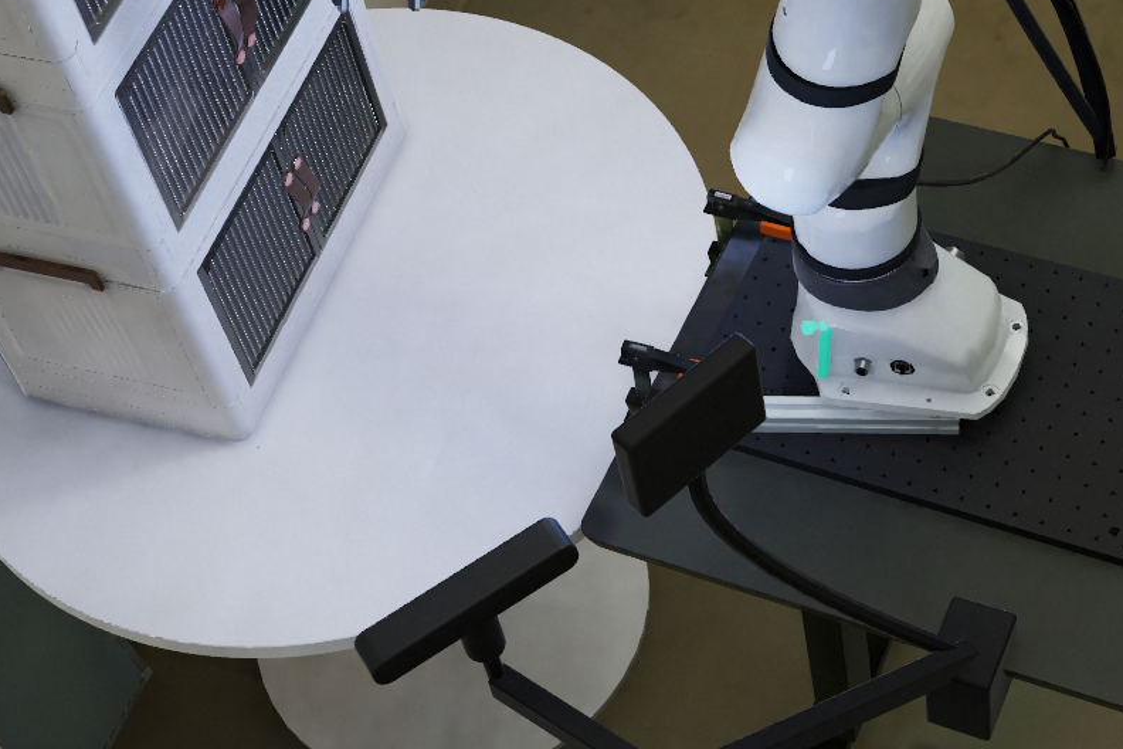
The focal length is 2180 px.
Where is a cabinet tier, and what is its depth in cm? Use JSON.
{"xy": [75, 195], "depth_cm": 207.9}
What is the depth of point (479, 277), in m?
2.486
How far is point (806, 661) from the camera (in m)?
2.945
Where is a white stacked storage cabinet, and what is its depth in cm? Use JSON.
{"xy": [124, 335], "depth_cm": 226.9}
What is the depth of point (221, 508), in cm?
233.2
